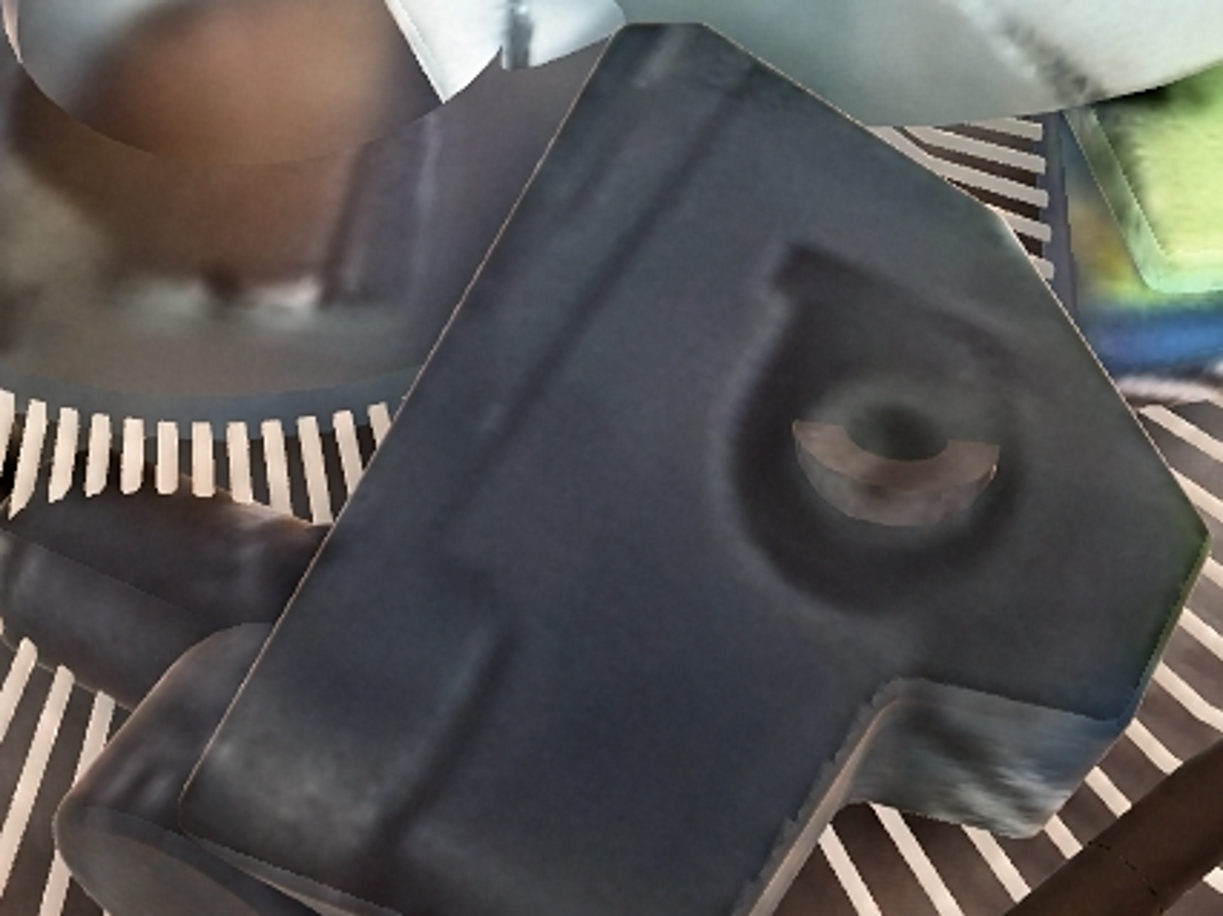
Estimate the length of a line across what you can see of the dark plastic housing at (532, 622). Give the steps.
Physical span ≈ 7.9 cm
Opposite edges: (101, 907), (1047, 283)
Span in the image = sqrt((1047 - 101)^2 + (907 - 283)^2) = 1133 px
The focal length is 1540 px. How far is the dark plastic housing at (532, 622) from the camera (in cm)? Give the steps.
Depth = focal length * physical span / span in the image = 1540 * 7.9 / 1133 = 10.7 cm
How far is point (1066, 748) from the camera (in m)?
0.101
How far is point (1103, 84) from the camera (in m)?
0.124
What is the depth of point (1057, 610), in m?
0.101
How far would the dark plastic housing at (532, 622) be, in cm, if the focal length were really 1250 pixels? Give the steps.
Depth = focal length * physical span / span in the image = 1250 * 7.9 / 1133 = 8.7 cm
